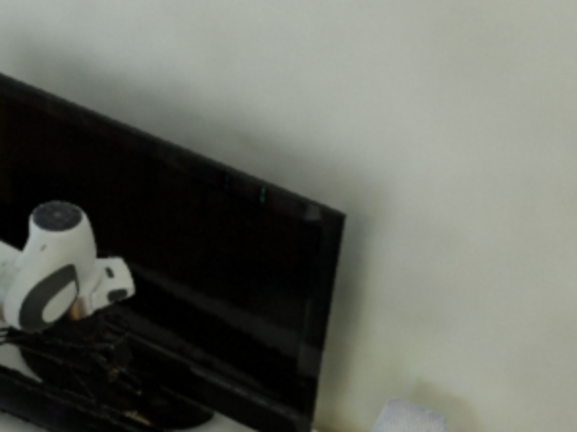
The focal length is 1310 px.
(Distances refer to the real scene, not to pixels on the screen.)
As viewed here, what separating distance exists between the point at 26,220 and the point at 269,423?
1.776 ft

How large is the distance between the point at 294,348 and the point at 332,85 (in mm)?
437

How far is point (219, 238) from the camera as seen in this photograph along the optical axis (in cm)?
203.6

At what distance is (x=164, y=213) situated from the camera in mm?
2064

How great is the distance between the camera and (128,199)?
2.089 m

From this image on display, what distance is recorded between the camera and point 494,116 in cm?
181.2

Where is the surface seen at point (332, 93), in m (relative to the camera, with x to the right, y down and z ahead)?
(0.065, -0.181, 1.936)

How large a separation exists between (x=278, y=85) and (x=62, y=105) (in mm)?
342

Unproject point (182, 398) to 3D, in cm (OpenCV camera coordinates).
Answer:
(-18.8, 32.3, 231.7)

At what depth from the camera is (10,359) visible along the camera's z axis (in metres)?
2.360

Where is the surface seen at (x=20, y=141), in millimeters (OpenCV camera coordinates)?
(-441, -122, 2139)

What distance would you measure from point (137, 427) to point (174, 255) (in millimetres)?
296

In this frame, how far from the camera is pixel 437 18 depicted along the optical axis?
1779 mm

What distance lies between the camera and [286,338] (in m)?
2.086

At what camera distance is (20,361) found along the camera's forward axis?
235.9 centimetres

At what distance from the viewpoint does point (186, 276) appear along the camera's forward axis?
2.122 metres

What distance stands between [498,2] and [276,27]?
1.175ft

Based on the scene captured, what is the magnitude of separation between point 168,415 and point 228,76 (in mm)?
632
